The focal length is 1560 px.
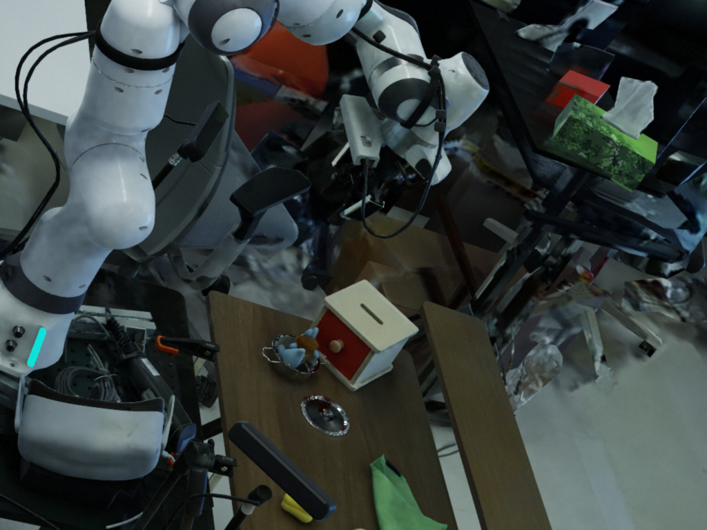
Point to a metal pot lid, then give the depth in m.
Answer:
[328, 420], 2.805 m

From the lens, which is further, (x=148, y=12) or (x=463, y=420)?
(x=463, y=420)

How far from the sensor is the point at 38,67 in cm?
267.3

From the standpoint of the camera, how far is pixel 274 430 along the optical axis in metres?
2.713

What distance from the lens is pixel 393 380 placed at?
301.0cm

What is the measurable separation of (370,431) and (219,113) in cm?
64.4

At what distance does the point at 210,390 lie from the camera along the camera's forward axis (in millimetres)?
3750

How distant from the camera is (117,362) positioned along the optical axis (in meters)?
2.464

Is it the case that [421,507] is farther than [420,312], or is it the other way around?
[420,312]

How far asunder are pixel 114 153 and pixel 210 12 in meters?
0.300

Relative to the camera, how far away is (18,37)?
2.710 m

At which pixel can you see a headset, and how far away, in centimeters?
(59, 460), 222.0 centimeters

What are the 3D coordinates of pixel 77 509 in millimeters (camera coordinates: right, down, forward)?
(-401, 356, 2263)

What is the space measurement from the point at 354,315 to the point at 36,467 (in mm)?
838

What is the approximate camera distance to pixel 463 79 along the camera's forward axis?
230.7cm

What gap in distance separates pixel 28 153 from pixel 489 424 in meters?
1.859

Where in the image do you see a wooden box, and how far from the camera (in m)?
(345, 330), 2.892 m

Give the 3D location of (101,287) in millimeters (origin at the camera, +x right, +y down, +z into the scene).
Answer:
(-433, 39, 2675)

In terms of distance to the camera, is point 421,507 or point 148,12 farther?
point 421,507

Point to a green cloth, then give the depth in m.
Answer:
(393,498), 2.711 m

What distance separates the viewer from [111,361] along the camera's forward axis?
8.280 ft
